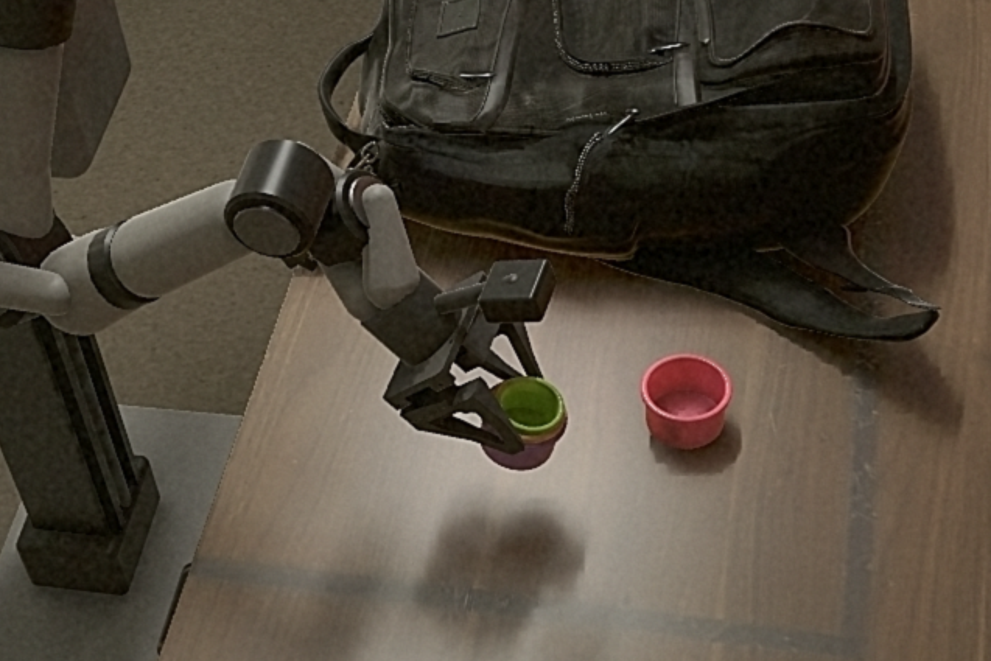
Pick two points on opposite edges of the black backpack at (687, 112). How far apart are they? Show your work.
Physical size ≈ 44.7 cm
Edges: (350, 148), (912, 89)
Size in pixels = √((912 - 350)² + (148 - 89)²) = 565 px
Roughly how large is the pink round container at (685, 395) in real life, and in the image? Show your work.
Physical size ≈ 7.3 cm
Edges: (686, 354), (686, 449)
Size in pixels = 449 - 354 = 95 px
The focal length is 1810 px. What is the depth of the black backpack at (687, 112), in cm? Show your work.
Distance = focal length · physical size / size in pixels = 1810 · 44.7 / 565 = 143.2 cm
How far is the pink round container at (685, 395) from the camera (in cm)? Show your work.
Distance = focal length · physical size / size in pixels = 1810 · 7.3 / 95 = 139.1 cm
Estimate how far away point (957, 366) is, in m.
1.397
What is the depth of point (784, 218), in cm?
145.4
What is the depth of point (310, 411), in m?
1.465
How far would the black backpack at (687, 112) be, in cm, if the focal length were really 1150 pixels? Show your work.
Distance = focal length · physical size / size in pixels = 1150 · 44.7 / 565 = 91.0 cm
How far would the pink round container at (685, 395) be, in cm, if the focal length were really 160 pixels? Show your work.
Distance = focal length · physical size / size in pixels = 160 · 7.3 / 95 = 12.3 cm
